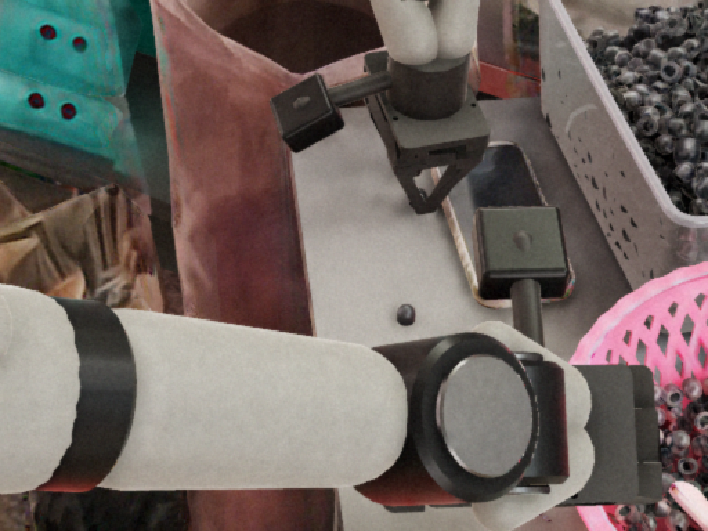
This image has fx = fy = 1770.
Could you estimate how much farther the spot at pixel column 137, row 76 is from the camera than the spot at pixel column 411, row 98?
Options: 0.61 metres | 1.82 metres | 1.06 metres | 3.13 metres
1.06 metres
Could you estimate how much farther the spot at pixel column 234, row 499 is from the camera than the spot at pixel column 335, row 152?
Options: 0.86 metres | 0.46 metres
0.46 metres
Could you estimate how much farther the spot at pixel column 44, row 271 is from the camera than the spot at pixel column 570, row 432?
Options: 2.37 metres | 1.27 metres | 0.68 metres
1.27 metres
